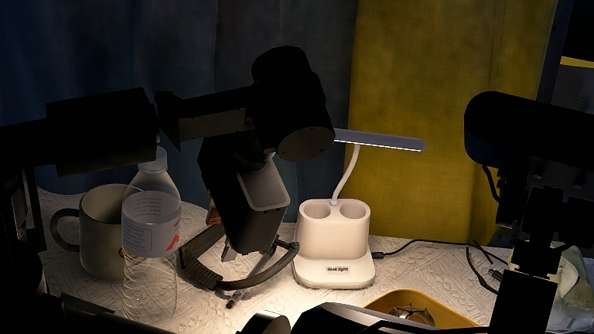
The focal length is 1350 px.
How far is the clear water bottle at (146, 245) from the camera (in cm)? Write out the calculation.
Physical size ≈ 6.4 cm
Opposite edges: (122, 245), (179, 245)
Size in pixels = 179 − 122 = 57 px
Depth = focal length × physical size / size in pixels = 1350 × 6.4 / 57 = 151.6 cm
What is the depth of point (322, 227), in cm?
166.8
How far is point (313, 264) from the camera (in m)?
1.681
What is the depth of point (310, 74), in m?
1.302
